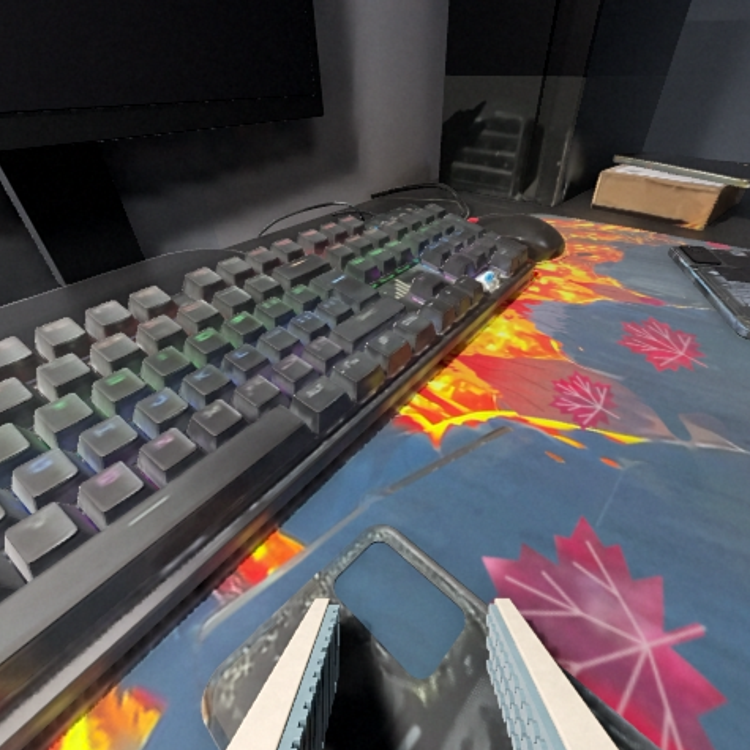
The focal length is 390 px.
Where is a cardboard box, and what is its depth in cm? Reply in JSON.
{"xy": [678, 191], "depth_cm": 42.8}
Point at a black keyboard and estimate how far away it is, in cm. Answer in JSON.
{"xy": [49, 525], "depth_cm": 11.4}
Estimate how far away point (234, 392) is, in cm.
16.0
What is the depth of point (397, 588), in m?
0.131
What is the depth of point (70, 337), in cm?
16.3
